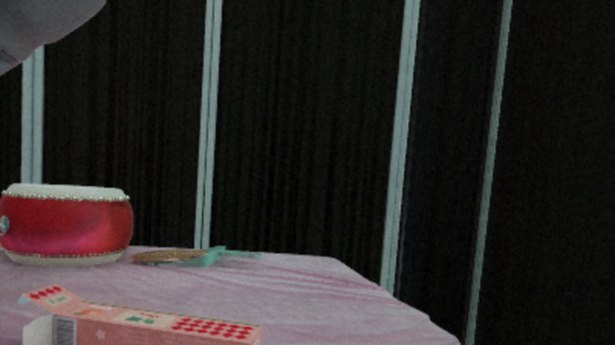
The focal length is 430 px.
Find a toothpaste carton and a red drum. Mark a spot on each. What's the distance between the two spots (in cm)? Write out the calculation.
Toothpaste carton: pixel (159, 336), depth ≈ 35.0 cm
Red drum: pixel (25, 211), depth ≈ 69.1 cm
Gap in the image plane ≈ 30.9 cm
Depth gap = 69.1 - 35.0 = 34.1 cm
Straight-line distance = √(gap in the image plane² + depth gap²) = √(30.9² + 34.1²) = 46.0 cm
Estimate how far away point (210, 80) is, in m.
1.278
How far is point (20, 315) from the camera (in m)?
0.471
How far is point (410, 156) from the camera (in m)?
1.259
